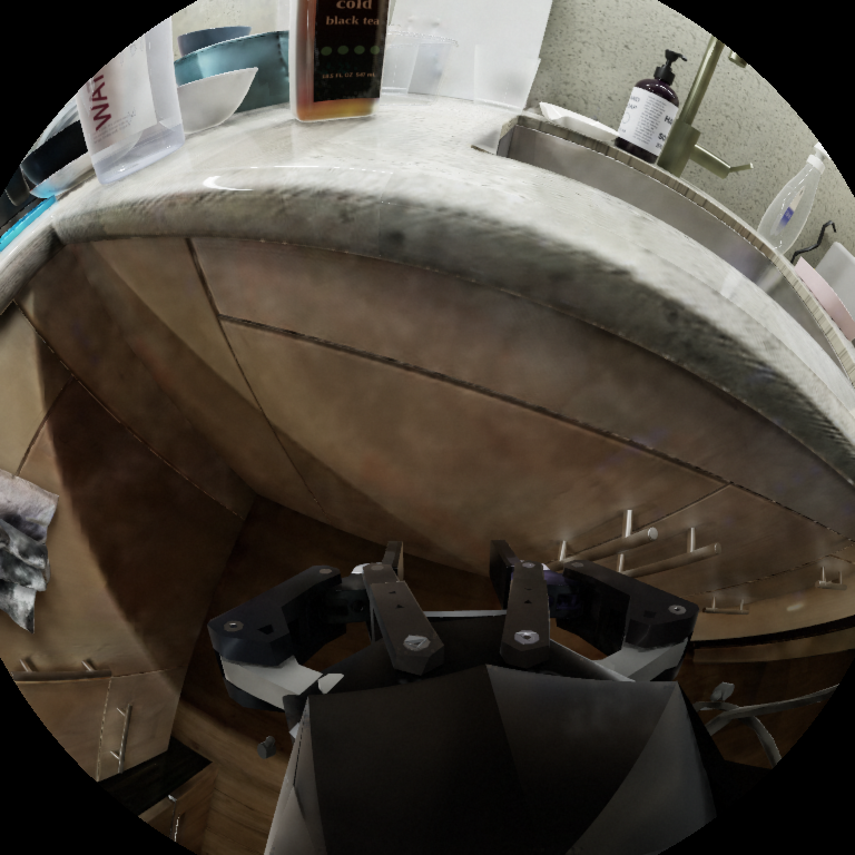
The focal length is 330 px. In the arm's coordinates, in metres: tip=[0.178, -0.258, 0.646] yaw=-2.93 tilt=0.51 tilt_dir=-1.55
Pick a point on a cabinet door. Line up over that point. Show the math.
Cabinet door: at (433, 446)
Where the gripper would land: (401, 593)
Offset right in the picture ≈ 0.001 m
Offset up in the picture ≈ 0.093 m
Picture right, in the arm's axes = (cos(yaw), sin(yaw)) = (cos(-2.93), sin(-2.93)) = (-0.978, -0.210)
Picture up, in the arm's axes = (-sin(yaw), cos(yaw)) = (0.210, -0.978)
Move = offset right × picture right + offset up × picture up = 0.001 × (-0.978, -0.210) + 0.093 × (0.210, -0.978) = (0.019, -0.091) m
New position = tip + move = (0.178, -0.258) + (0.019, -0.091) = (0.197, -0.349) m
Length of the move = √(0.019² + (-0.091)²) = 0.093 m
Lined up already (within 0.02 m)? 0.093 ≥ 0.02, so no
